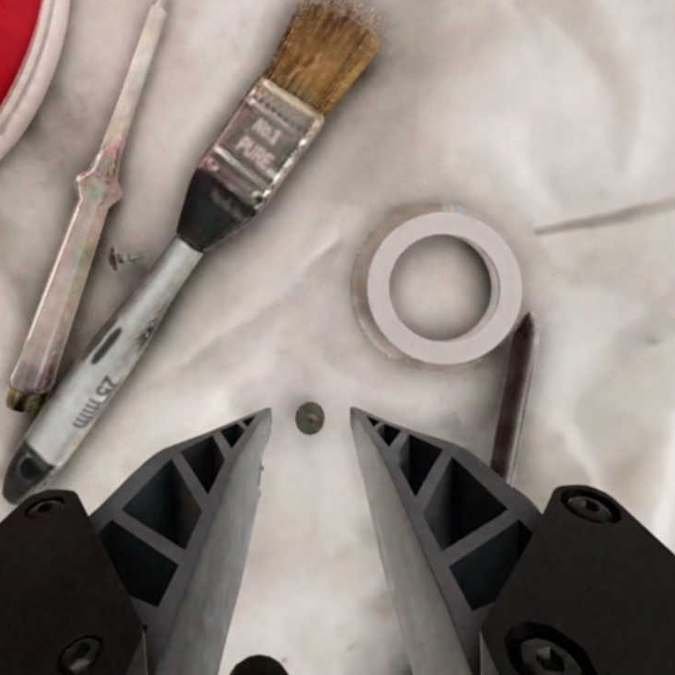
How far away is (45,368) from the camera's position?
0.372 feet

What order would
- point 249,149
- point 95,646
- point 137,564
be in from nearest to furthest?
1. point 95,646
2. point 137,564
3. point 249,149

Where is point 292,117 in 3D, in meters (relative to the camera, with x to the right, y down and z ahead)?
(-0.013, -0.064, 0.103)

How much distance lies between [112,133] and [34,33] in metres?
0.035

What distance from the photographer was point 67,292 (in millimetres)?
110

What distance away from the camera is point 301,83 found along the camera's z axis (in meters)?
0.103

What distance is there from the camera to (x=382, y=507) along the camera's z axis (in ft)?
0.275

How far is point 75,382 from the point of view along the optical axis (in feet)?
0.380

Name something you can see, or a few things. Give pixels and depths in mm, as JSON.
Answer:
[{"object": "white tape roll", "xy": [461, 356], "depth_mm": 119}, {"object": "paint brush", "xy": [297, 89], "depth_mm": 103}, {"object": "black screwdriver", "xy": [517, 394], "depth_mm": 120}, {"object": "slim whitish screwdriver", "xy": [31, 369], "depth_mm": 111}]

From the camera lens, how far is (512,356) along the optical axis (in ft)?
0.396

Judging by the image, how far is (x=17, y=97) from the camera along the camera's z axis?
0.311ft

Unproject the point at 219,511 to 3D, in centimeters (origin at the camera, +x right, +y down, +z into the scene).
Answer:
(-1.9, 2.4, 6.6)

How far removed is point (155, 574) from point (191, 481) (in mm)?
14

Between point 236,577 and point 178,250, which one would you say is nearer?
point 236,577

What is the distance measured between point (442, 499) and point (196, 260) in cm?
8.5

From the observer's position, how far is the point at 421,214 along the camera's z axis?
118 mm

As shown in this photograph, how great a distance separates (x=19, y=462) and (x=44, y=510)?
3.53 inches

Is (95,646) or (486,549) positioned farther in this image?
(486,549)
